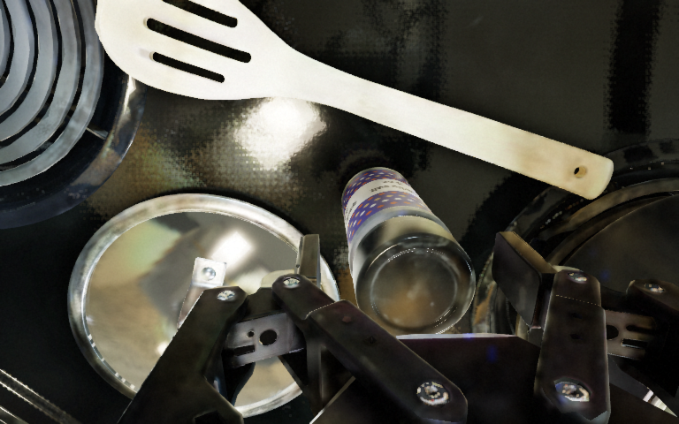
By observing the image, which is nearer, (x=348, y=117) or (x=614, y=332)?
(x=614, y=332)

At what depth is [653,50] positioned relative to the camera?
0.725ft

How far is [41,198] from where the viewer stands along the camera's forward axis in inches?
9.19

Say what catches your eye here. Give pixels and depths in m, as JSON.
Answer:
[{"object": "slotted wooden spatula", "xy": [133, 49], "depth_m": 0.201}, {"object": "purple spice jar", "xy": [385, 199], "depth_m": 0.172}]

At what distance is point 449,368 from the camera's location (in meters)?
0.085

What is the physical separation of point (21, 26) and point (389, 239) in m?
0.216

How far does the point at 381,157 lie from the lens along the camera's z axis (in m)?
0.235

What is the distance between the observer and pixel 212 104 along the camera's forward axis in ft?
0.725

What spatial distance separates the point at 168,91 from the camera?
0.208 m

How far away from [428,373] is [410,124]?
0.558 ft

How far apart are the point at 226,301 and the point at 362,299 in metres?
0.051

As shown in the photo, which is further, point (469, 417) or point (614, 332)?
point (614, 332)

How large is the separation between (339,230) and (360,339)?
0.547ft

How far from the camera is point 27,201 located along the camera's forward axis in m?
0.236

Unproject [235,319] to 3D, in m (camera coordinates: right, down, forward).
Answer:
(-0.028, 0.029, 0.103)

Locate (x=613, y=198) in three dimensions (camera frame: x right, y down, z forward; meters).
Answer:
(0.170, -0.009, 0.238)

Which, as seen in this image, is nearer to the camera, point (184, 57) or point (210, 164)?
point (184, 57)

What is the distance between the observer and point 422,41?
21.4 cm
